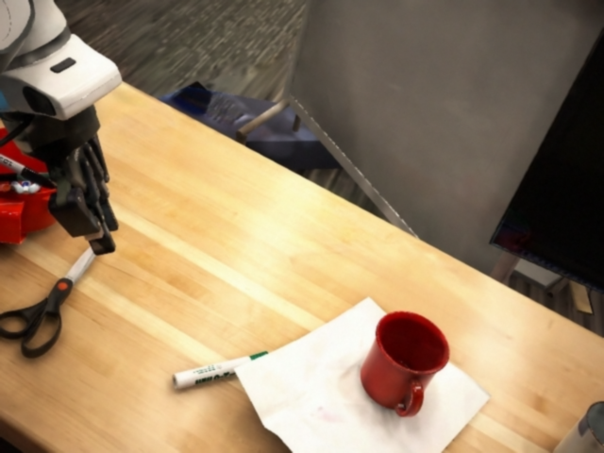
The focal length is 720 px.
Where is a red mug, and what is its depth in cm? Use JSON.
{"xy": [414, 346], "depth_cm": 87.5}
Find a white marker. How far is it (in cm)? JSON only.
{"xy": [183, 379], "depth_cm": 78.3}
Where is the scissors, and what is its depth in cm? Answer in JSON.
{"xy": [61, 290], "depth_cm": 83.5}
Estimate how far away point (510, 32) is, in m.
1.84
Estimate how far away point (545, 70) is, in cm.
177.5
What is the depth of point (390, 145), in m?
2.33
